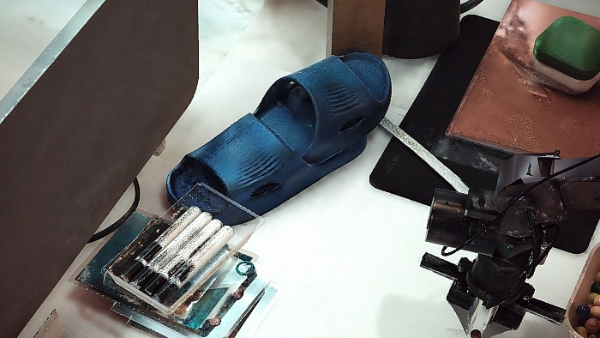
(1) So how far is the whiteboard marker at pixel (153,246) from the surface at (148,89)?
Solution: About 21 cm
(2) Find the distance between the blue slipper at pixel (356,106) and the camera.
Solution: About 208 cm
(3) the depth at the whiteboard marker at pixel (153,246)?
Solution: About 192 cm
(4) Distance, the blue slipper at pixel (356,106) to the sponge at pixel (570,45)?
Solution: About 32 cm
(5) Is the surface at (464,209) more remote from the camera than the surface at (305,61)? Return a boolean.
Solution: False
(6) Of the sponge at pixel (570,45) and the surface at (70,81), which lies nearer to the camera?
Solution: The surface at (70,81)
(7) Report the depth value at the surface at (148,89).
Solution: About 201 cm
